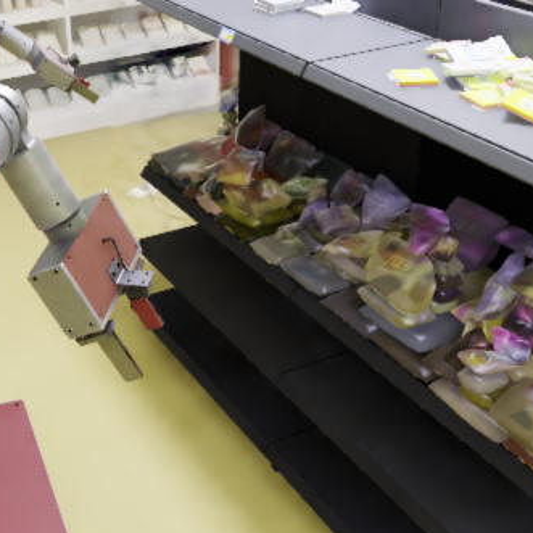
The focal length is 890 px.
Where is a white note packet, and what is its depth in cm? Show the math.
Location: (466, 52)
Edges: (449, 57), (507, 45)
Size in pixels = sqrt((507 - 449)**2 + (57 - 45)**2) = 59 px
Real size ~ 11.8 cm
Depth = focal length * real size / size in pixels = 890 * 11.8 / 59 = 178.0 cm
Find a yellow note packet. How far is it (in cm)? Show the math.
Location: (400, 74)
Edges: (390, 78), (437, 78)
Size in pixels = 437 - 390 = 47 px
Real size ~ 9.2 cm
Depth = focal length * real size / size in pixels = 890 * 9.2 / 47 = 174.2 cm
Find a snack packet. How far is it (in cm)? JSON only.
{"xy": [253, 121], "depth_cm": 247.7}
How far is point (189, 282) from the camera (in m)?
2.771
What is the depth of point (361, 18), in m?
2.199
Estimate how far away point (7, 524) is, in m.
1.977
